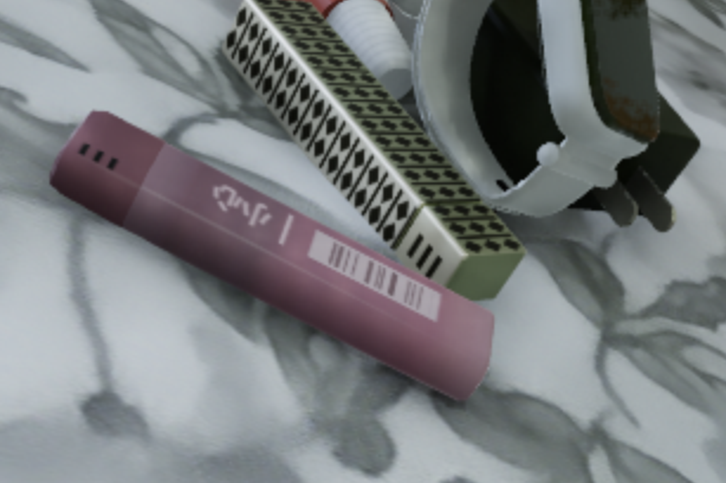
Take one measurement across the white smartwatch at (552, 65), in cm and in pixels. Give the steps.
Real span ≈ 4.9 cm
Edge pixels: (414, 81), (652, 55)
Apparent span = √((652 − 414)² + (81 − 55)²) = 239 px
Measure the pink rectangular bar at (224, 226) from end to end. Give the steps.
Real span ≈ 7.8 cm
Edge pixels: (66, 144), (489, 365)
Apparent span = √((489 − 66)² + (365 − 144)²) = 477 px
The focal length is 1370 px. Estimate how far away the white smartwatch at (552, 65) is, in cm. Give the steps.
Distance = focal length × real span / apparent span = 1370 × 4.9 / 239 = 28.1 cm
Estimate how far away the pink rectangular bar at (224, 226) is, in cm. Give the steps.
Distance = focal length × real span / apparent span = 1370 × 7.8 / 477 = 22.4 cm
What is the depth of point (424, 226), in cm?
25.3
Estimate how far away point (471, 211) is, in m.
0.259
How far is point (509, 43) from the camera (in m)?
0.303
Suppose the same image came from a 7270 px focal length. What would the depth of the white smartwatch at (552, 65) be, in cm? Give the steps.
Distance = focal length × real span / apparent span = 7270 × 4.9 / 239 = 149.1 cm
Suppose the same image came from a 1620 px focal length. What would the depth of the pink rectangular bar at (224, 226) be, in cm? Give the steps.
Distance = focal length × real span / apparent span = 1620 × 7.8 / 477 = 26.5 cm
